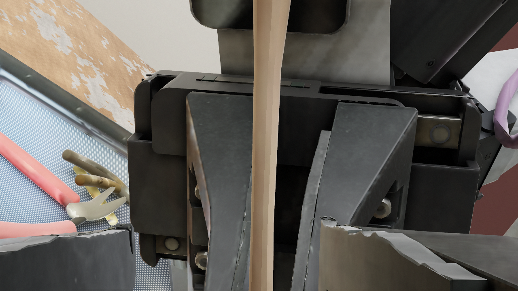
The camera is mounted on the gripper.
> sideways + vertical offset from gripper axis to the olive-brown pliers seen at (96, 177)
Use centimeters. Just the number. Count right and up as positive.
-13.3, -13.4
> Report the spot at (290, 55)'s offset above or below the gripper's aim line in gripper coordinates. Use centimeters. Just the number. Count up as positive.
2.0
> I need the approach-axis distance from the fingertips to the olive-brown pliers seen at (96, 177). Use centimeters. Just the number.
39.7
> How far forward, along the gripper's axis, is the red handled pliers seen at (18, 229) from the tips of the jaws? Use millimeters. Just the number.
287
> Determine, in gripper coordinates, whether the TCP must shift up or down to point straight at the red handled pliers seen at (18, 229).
down
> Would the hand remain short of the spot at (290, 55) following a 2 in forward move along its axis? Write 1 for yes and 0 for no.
1
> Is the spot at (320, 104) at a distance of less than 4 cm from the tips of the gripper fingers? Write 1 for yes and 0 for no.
0
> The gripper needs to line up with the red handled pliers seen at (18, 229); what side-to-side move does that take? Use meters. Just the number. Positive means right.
-0.158
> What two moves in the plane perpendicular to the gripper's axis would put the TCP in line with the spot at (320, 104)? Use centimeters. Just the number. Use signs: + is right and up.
2.2, 1.1
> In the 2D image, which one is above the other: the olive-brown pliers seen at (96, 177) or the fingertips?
the olive-brown pliers seen at (96, 177)
